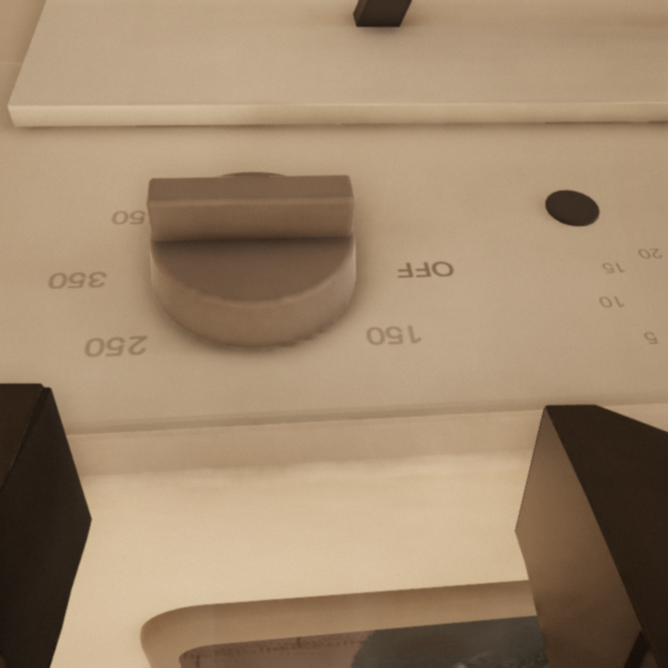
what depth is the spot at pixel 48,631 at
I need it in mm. approximately 74 millimeters
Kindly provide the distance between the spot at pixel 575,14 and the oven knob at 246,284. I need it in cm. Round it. approximately 15 centimeters
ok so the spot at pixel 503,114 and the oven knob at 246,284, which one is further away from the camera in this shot the spot at pixel 503,114
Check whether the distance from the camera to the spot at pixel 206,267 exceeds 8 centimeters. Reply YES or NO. YES
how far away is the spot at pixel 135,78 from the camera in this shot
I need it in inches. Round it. approximately 7 inches
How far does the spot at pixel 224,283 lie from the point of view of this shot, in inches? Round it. approximately 5 inches
